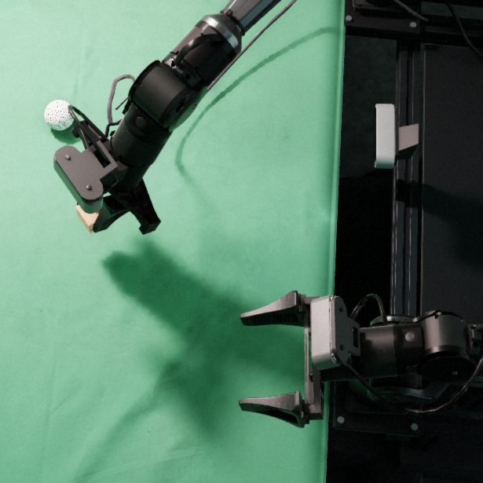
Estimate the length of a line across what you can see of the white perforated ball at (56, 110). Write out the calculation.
True size ≈ 4.0 cm
Opposite edges: (53, 100), (62, 129)
Apparent size = sqrt((62 - 53)^2 + (129 - 100)^2) = 30 px
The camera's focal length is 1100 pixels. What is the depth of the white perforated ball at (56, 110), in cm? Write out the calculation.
Distance from the camera = focal length * true size / apparent size = 1100 * 4.0 / 30 = 146.7 cm
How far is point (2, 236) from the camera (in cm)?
144.0
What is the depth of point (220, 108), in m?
1.518
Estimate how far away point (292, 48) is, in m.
1.556
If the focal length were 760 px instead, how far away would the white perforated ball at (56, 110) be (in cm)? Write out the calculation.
Distance from the camera = focal length * true size / apparent size = 760 * 4.0 / 30 = 101.3 cm
